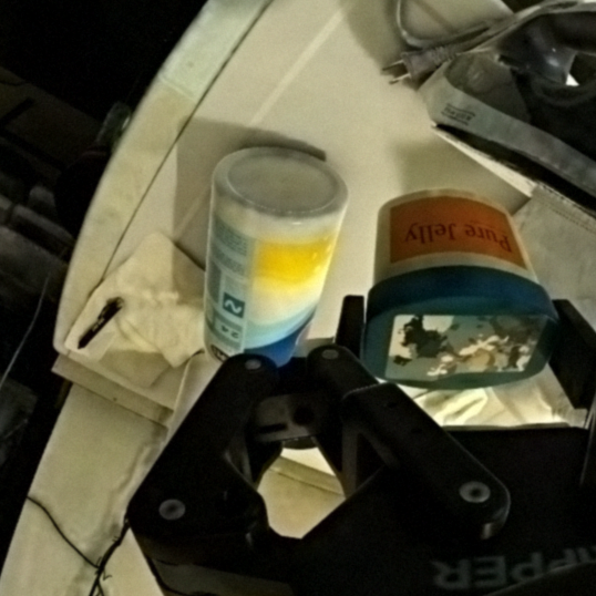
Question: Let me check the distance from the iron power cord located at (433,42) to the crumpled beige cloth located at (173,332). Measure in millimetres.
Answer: As the crow flies, the iron power cord located at (433,42) to the crumpled beige cloth located at (173,332) is 424 millimeters.

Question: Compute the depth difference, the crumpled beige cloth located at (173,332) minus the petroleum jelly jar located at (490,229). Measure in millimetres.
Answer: Seen from the camera, the crumpled beige cloth located at (173,332) lies further off than the petroleum jelly jar located at (490,229) by about 405 millimeters.

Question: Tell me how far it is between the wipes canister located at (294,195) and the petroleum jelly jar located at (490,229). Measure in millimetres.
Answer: A straight line from the wipes canister located at (294,195) to the petroleum jelly jar located at (490,229) would be 215 millimeters long.

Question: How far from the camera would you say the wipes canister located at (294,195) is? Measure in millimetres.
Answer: From where the picture was taken, the wipes canister located at (294,195) is about 359 millimeters away.

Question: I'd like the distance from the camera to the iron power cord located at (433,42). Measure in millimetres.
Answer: In this image, the depth of the iron power cord located at (433,42) is roughly 317 millimeters.

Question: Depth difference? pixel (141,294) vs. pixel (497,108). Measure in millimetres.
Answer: The offset in depth of pixel (141,294) relative to pixel (497,108) is 312 millimeters.

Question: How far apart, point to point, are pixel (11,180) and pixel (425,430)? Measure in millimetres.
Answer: Pixel (11,180) and pixel (425,430) are 1574 millimeters apart.

